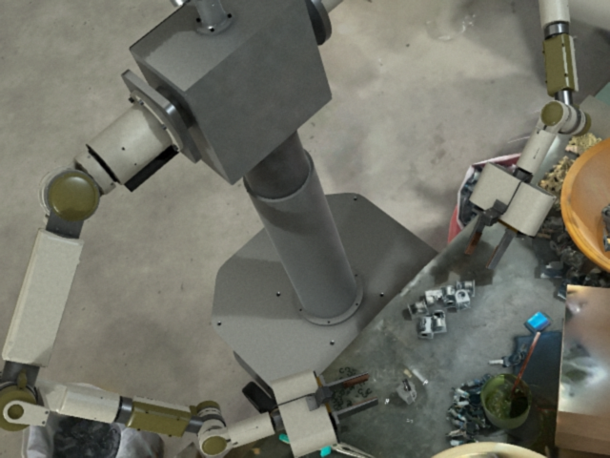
Which is nearest the camera out of pixel (283, 295) and the green pot located at (497, 402)? Reply in plain English.
Answer: I'd say the green pot located at (497, 402).
How far from the camera would you say pixel (369, 404) is, in m? Roughly is fine. Reply in plain English.
Answer: About 1.5 meters from the camera.
I'd like the distance from the camera to pixel (160, 50). Answer in m. Roughly is fine. Reply in plain English.
Answer: Somewhere near 1.4 meters.
Work out how far pixel (305, 48) is from the camera's viewpoint. Answer in m. Roughly is fine. Reply in plain English.
Answer: I'd say 1.5 meters.
